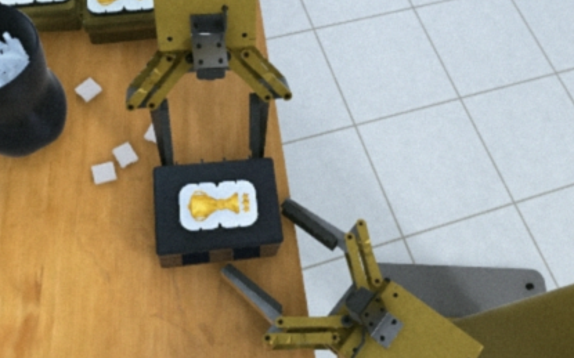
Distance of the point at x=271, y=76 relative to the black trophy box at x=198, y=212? 14.2 cm
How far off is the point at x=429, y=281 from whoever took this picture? 132.0 cm
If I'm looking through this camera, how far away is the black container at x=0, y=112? 47.7 cm
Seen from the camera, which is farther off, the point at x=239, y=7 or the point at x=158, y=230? the point at x=158, y=230
